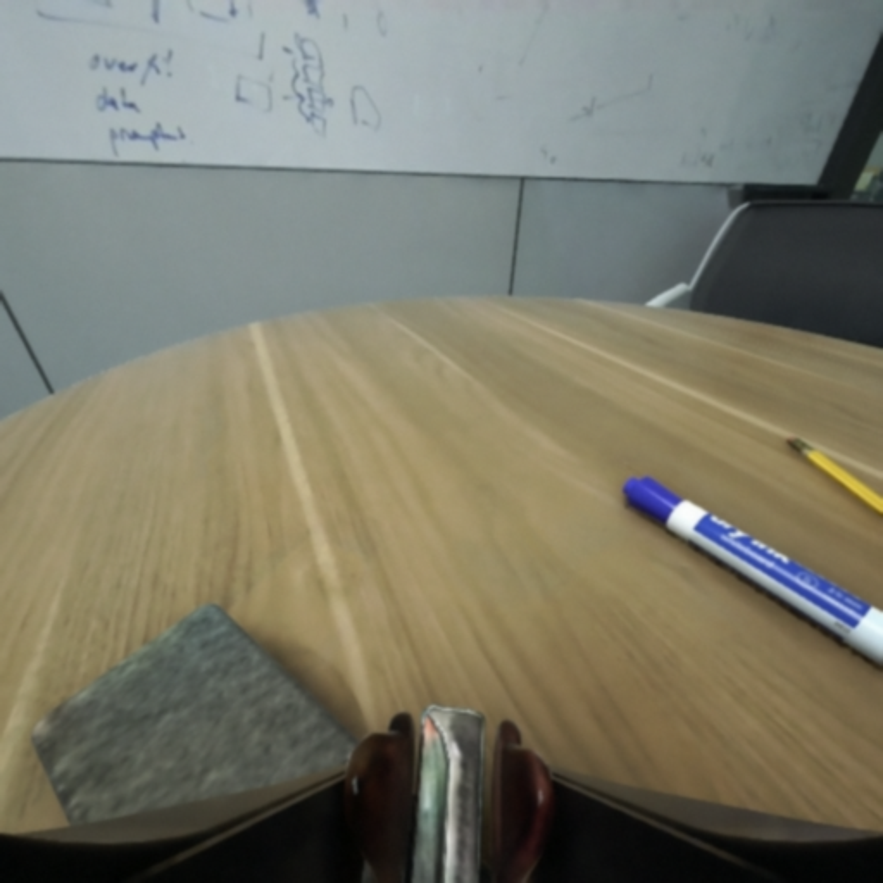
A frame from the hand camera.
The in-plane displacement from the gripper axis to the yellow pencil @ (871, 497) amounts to 24.9 centimetres right and 1.2 centimetres up.
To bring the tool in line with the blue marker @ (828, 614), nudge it right.
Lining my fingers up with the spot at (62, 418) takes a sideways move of 28.4 centimetres left.
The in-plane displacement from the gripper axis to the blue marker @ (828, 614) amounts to 15.5 centimetres right and 1.4 centimetres down.
